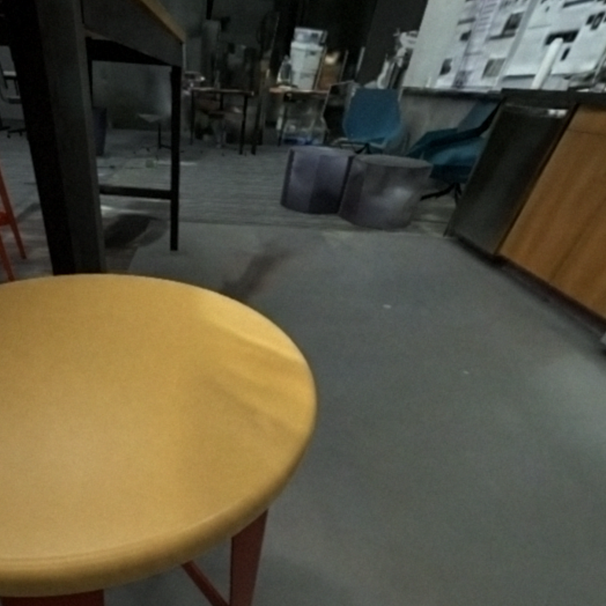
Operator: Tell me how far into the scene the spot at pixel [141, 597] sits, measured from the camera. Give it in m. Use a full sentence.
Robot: From the viewpoint of this photo, the spot at pixel [141, 597] is 0.600 meters away.
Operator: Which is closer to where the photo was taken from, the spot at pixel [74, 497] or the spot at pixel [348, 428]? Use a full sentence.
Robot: Comparing the spot at pixel [74, 497] and the spot at pixel [348, 428], the smaller distance from the camera belongs to the spot at pixel [74, 497].
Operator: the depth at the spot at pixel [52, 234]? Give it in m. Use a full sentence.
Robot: In this image, the depth of the spot at pixel [52, 234] is roughly 0.699 meters.
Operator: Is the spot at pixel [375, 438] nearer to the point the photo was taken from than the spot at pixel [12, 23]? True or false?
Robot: false
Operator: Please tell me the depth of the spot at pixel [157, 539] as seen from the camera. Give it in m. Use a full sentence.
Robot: In camera coordinates, the spot at pixel [157, 539] has a depth of 0.140 meters.
